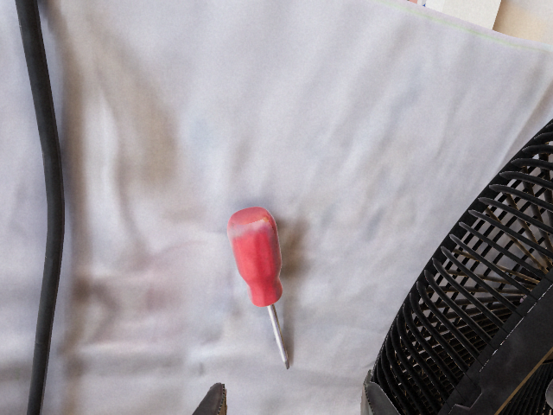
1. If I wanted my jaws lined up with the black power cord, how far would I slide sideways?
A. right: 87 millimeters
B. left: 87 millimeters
B. left: 87 millimeters
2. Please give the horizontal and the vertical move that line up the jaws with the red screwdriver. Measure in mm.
left: 16 millimeters and up: 1 millimeter
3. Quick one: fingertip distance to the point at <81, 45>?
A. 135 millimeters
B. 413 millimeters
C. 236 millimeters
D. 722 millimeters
A. 135 millimeters
